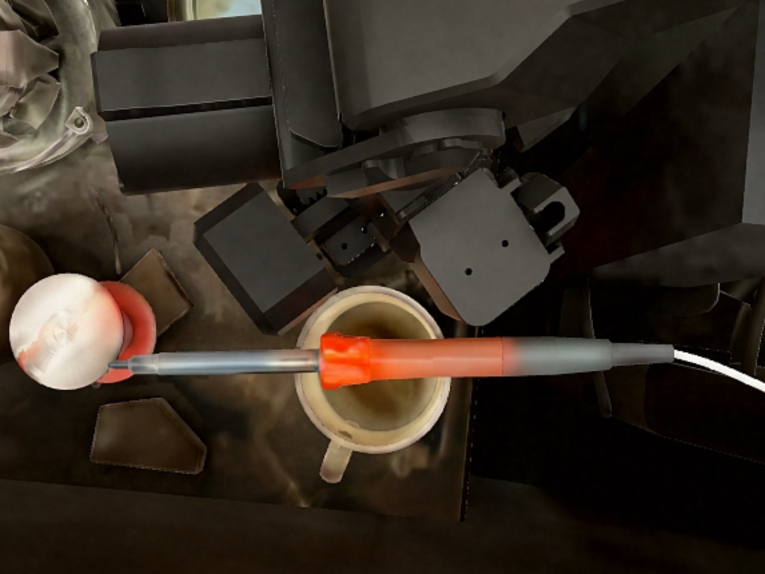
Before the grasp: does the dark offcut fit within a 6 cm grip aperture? yes
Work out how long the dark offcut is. 5.5 cm
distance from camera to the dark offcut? 49.5 cm
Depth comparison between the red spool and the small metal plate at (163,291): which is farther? the small metal plate
